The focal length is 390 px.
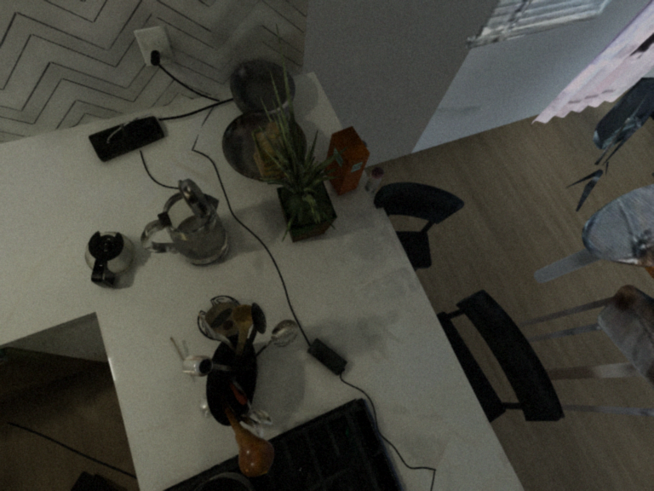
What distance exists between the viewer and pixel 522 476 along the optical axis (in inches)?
75.99

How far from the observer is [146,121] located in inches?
50.58

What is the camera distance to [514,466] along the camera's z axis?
1941mm

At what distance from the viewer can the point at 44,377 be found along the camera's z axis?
5.212 ft

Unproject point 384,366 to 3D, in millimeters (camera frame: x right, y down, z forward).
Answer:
(169, 356, 1135)

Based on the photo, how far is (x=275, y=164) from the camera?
1.14 m

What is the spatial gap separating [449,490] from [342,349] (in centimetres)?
46.3

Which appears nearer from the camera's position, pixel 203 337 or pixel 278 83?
pixel 203 337

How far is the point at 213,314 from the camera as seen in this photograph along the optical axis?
3.574 feet

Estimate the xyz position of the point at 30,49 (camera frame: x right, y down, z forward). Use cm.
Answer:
(-77.2, -50.8, 100.6)

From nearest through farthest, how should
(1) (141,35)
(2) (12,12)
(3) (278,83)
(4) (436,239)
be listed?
1. (2) (12,12)
2. (1) (141,35)
3. (3) (278,83)
4. (4) (436,239)

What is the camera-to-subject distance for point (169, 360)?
1069 millimetres

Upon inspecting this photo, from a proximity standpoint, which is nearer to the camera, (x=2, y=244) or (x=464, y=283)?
(x=2, y=244)

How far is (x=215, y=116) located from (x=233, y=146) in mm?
181

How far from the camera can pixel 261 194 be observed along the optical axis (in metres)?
1.28

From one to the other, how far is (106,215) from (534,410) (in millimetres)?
1455

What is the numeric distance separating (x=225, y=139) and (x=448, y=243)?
156.8 cm

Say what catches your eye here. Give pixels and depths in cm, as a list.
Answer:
- glass kettle (192,208): 91.8 cm
- potted plant (306,189): 105.0 cm
- bar stool (514,362): 123.0 cm
- black stovetop grate (362,453): 101.8 cm
- coffee carafe (109,274): 107.6 cm
